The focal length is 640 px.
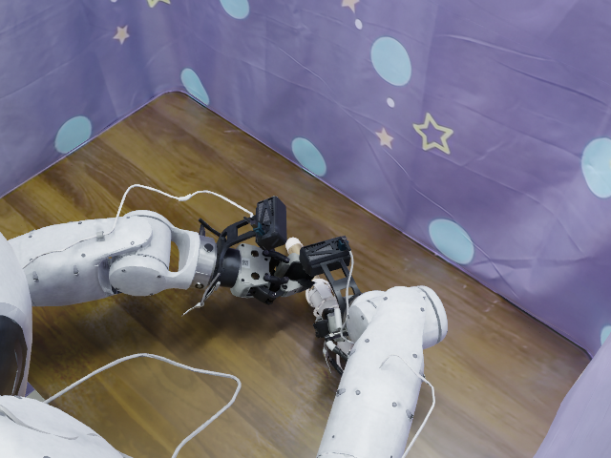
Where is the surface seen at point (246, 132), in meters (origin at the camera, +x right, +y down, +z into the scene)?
(-0.119, -0.196, 1.291)

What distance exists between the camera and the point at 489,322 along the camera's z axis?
1012 mm

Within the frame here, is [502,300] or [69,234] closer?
[69,234]

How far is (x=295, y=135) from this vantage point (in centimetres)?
117.7

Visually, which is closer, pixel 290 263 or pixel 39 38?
pixel 290 263

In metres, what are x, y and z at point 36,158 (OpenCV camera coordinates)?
(-0.507, -0.132, 1.204)

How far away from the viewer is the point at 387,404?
636 mm

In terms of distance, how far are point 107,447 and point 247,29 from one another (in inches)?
31.72

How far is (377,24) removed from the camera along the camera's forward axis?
0.874m

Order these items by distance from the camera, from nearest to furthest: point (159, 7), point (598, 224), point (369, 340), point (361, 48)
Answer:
point (369, 340) → point (598, 224) → point (361, 48) → point (159, 7)

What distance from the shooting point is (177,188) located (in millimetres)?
1199

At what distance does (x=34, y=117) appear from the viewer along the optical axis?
3.728 feet

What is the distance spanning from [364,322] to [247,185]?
1.774 ft

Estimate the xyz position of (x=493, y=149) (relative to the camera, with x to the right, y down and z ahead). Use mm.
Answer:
(255, -108, 868)

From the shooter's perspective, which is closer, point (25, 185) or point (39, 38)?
point (39, 38)

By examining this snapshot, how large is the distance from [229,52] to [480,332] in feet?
2.101

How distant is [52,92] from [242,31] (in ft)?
1.185

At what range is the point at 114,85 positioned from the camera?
126.4 cm

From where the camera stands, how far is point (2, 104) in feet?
3.497

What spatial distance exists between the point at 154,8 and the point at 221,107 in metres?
0.226

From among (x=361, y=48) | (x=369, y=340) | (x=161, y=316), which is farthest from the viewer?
(x=161, y=316)

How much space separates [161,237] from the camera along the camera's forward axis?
2.833ft

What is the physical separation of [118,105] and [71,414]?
0.642m
